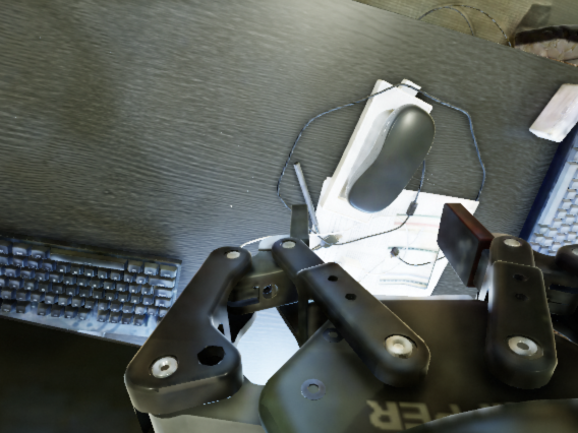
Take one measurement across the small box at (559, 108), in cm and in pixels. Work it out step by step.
Physical span ≈ 5.3 cm
Edges: (549, 101), (576, 121)
Span in pixels = √((576 − 549)² + (121 − 101)²) = 34 px
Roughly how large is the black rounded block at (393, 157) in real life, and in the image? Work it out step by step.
Physical span ≈ 16.7 cm
Edges: (361, 211), (424, 108)
Span in pixels = √((424 − 361)² + (211 − 108)²) = 121 px
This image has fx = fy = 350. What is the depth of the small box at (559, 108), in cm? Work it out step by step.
Distance = focal length × physical span / span in pixels = 350 × 5.3 / 34 = 54.6 cm
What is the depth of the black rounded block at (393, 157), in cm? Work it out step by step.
Distance = focal length × physical span / span in pixels = 350 × 16.7 / 121 = 48.3 cm
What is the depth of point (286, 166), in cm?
54.8
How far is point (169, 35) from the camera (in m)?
0.44
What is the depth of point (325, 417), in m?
0.07
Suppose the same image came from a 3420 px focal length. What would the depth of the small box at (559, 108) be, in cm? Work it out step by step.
Distance = focal length × physical span / span in pixels = 3420 × 5.3 / 34 = 533.1 cm
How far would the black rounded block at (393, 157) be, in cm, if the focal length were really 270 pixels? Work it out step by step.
Distance = focal length × physical span / span in pixels = 270 × 16.7 / 121 = 37.3 cm
